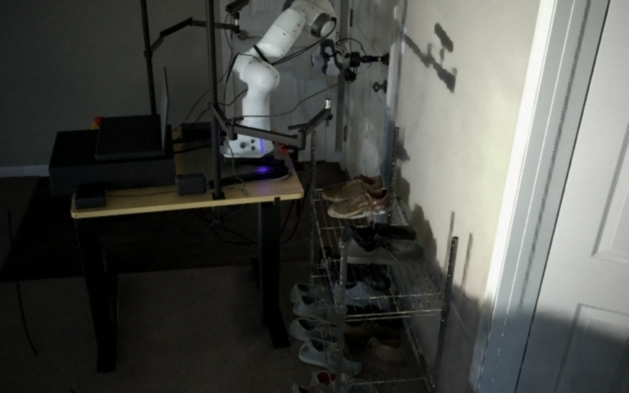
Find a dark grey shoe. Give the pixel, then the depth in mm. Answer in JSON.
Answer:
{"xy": [373, 250], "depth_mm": 2570}

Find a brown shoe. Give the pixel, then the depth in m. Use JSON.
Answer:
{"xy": [365, 199], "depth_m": 2.891}

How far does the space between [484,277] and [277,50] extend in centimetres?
117.9

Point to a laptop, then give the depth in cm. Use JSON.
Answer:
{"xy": [120, 145], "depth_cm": 257.2}

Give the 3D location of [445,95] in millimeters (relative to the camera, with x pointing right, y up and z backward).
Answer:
(483, 372, -2461)

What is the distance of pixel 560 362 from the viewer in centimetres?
219.9

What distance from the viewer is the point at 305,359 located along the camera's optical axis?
2.95m

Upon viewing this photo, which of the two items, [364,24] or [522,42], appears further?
[364,24]

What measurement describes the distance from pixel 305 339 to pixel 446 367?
0.72 meters

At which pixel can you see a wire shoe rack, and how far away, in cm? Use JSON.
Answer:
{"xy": [340, 342], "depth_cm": 240.8}

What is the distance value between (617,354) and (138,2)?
124.27 inches

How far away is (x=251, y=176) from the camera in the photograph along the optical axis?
2.64 metres

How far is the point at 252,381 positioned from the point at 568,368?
1.30 meters

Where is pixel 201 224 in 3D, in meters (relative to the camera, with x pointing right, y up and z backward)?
(-0.660, -0.166, -3.924)

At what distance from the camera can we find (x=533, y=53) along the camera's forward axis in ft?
5.70

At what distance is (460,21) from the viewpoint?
227.4cm

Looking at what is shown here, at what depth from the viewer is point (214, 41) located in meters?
2.24

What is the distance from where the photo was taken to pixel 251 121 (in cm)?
271.8

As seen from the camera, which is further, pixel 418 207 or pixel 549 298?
pixel 418 207

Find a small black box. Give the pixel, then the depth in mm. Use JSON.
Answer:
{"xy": [88, 196], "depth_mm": 2436}

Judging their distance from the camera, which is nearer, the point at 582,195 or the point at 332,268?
the point at 582,195

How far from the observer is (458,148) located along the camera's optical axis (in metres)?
2.37
